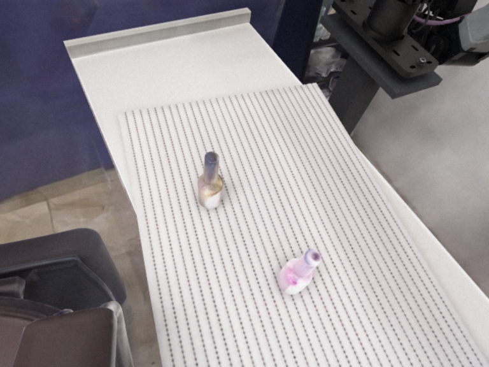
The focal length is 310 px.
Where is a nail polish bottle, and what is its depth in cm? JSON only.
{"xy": [290, 287], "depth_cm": 28.5}
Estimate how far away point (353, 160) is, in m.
0.405
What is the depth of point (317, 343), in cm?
28.5
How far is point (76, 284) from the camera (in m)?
0.519
